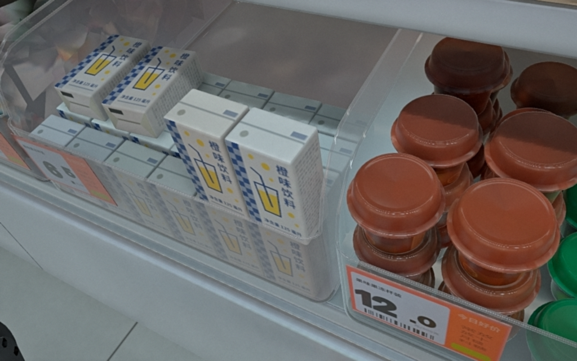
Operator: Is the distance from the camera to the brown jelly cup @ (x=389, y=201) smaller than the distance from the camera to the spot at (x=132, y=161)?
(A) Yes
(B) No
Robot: A
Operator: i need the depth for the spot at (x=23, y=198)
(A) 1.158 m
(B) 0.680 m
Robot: B
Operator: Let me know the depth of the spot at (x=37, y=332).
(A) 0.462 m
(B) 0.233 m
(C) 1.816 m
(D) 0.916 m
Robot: D
